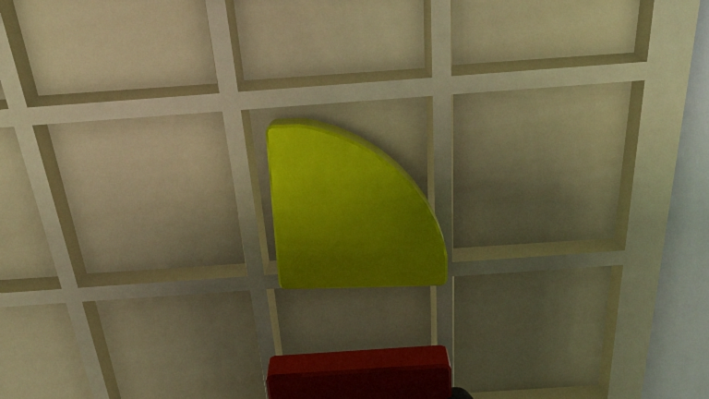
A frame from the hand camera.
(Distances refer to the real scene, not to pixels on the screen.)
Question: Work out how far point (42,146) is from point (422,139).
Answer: 5.5 centimeters

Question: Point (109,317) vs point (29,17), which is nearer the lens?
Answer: point (29,17)

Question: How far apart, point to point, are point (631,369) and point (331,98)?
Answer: 6.9 centimeters

